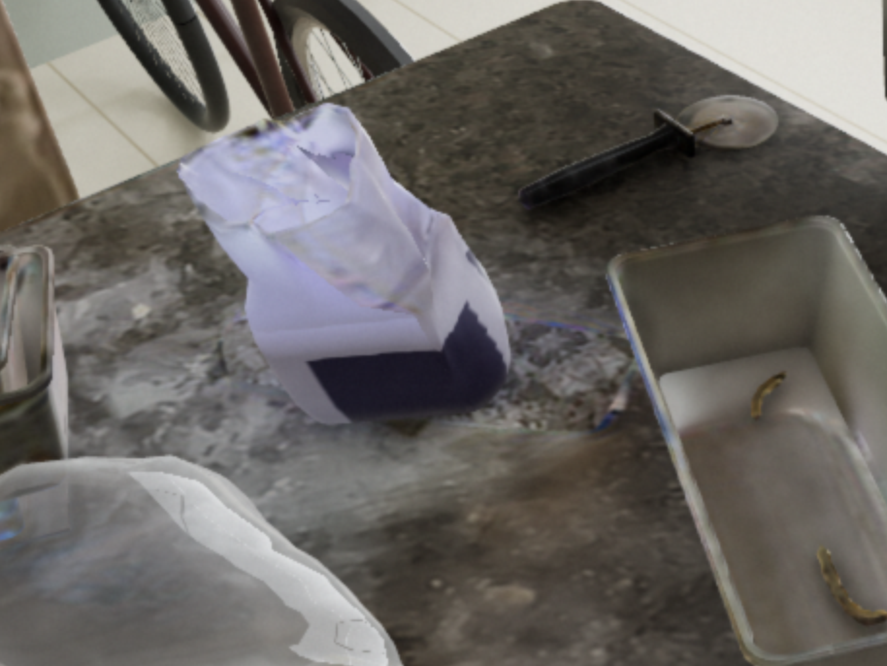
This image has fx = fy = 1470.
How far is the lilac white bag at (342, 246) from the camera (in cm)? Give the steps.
Physical size ~ 17.4 cm
Edge pixels: (286, 122), (421, 417)
Apparent size = sqrt((421 - 286)**2 + (417 - 122)**2) = 324 px
Depth = focal length * physical size / apparent size = 1470 * 17.4 / 324 = 78.9 cm
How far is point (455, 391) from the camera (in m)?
0.810
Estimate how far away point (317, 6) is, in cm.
151.8
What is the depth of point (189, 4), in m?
2.181
